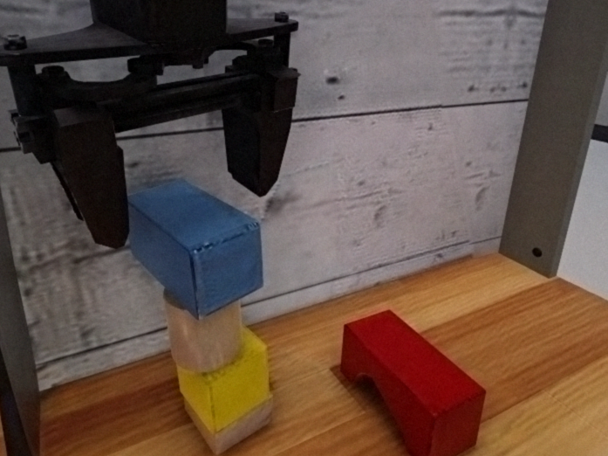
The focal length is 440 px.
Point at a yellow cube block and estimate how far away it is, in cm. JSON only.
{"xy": [214, 392], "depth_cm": 16.8}
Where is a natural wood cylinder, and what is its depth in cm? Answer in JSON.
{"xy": [216, 347], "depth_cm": 16.5}
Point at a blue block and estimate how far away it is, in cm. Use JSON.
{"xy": [174, 251], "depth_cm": 15.2}
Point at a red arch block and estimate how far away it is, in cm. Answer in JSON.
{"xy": [443, 410], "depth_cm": 16.9}
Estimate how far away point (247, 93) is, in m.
0.16
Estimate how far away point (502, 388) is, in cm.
21.8
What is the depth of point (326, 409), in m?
0.20
